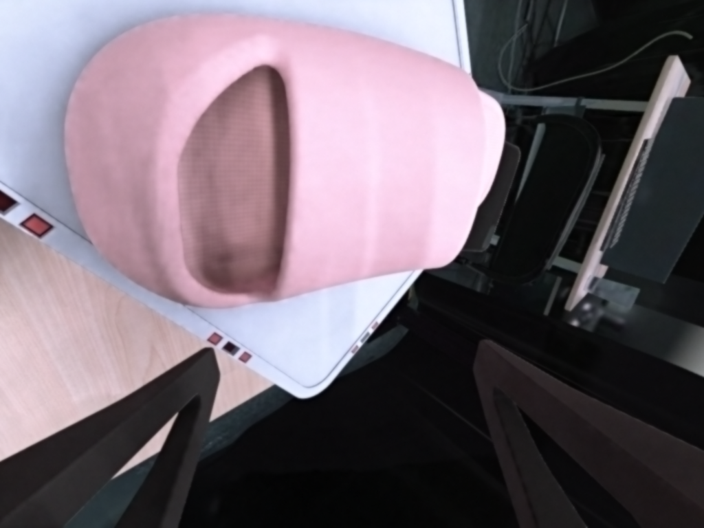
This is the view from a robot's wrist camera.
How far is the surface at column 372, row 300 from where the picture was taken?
9.9 inches
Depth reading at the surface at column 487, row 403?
4.0 inches
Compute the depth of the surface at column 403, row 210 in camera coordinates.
4.8 inches
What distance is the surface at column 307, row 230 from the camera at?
4.2 inches
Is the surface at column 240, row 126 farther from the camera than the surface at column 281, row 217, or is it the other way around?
The surface at column 281, row 217
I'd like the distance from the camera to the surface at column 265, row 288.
5.1 inches
